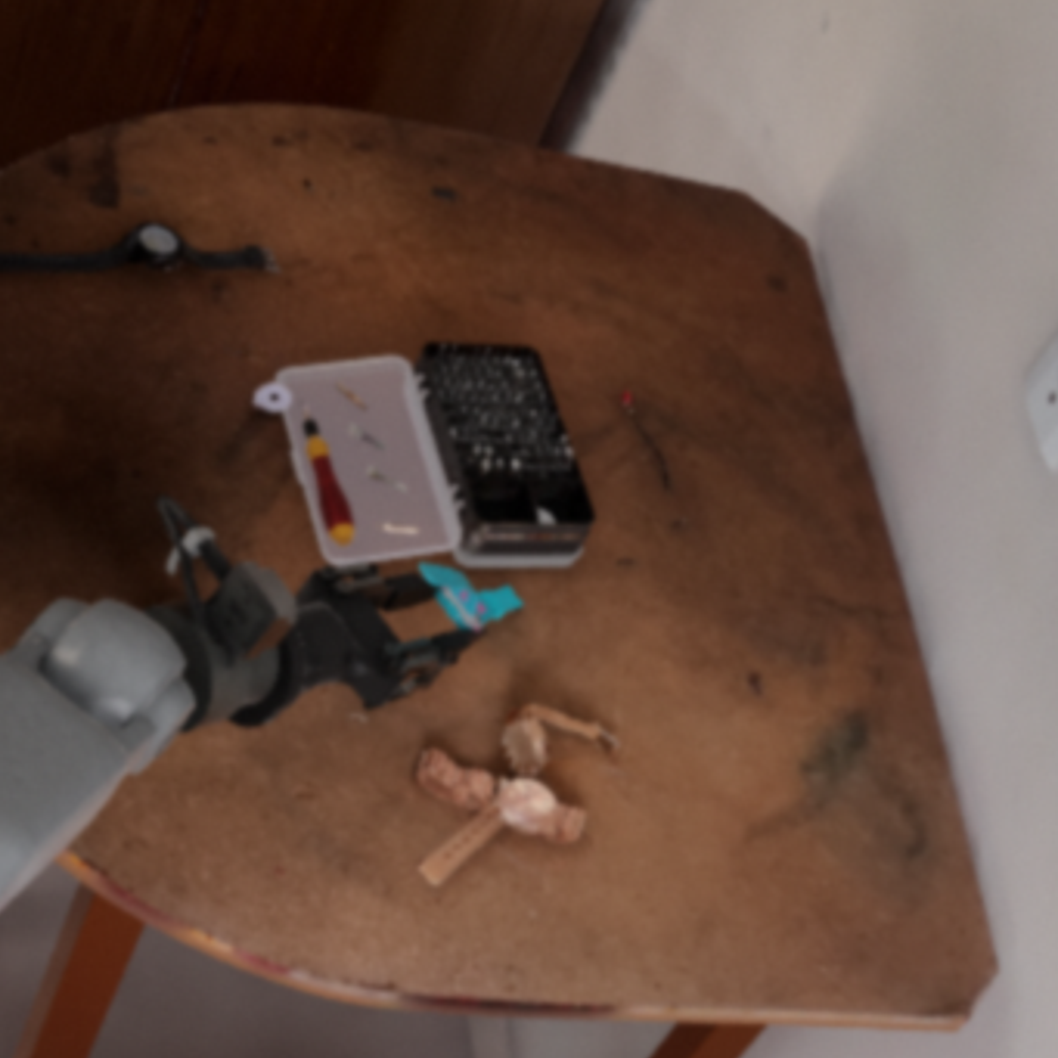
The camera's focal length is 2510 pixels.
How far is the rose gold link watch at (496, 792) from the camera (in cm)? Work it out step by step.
Physical span ≈ 11.0 cm
Edge pixels: (422, 761), (581, 828)
Span in the image = √((581 − 422)² + (828 − 761)²) = 173 px
Distance = focal length × physical span / span in the image = 2510 × 11.0 / 173 = 159.6 cm
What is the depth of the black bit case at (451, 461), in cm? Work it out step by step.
Physical span ≈ 18.9 cm
Edge pixels: (304, 488), (570, 441)
Span in the image = √((570 − 304)² + (488 − 441)²) = 270 px
Distance = focal length × physical span / span in the image = 2510 × 18.9 / 270 = 175.7 cm
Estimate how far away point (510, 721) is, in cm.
164.9
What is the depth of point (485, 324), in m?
1.867
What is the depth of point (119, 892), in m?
1.495
